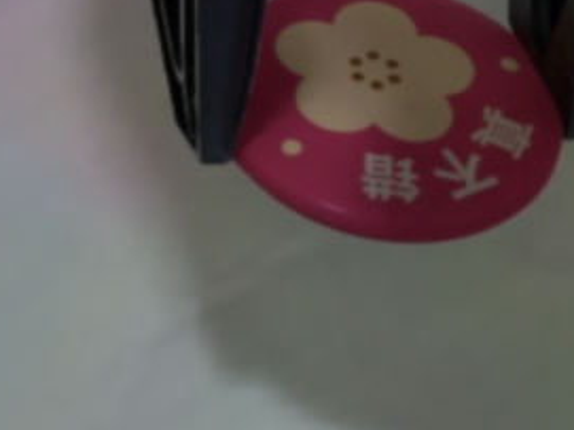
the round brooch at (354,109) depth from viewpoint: 18.3 inches
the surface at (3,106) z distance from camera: 21.3 inches
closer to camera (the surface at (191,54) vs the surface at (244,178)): The surface at (191,54)
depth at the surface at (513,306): 20.2 inches
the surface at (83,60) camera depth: 21.5 inches
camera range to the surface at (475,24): 19.0 inches
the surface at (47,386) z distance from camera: 20.0 inches
